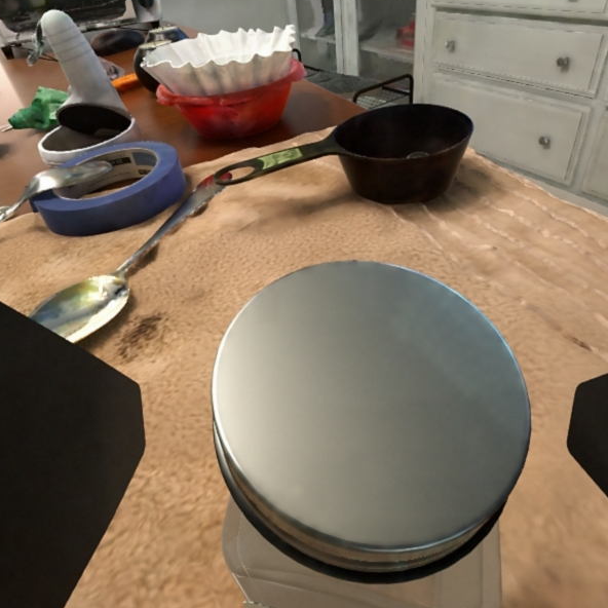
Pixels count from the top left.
Are the gripper fingertips closer than 0.6 m to the white coffee filters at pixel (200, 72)? Answer: yes
Are my fingertips within 0.086 m of the spot at pixel (577, 282)? Answer: no
is the gripper right of the spot at pixel (584, 538) Answer: no
can u tell if the spot at pixel (209, 111) is left or right of gripper
Use a full sentence. Answer: To center on the spot at pixel (209, 111), the arm must translate left.
image from the wrist: is it up or down to get on the spot at pixel (584, 538)
Use a full sentence. Answer: Per the wrist feed, pointing the jaws at the spot at pixel (584, 538) needs a move down.
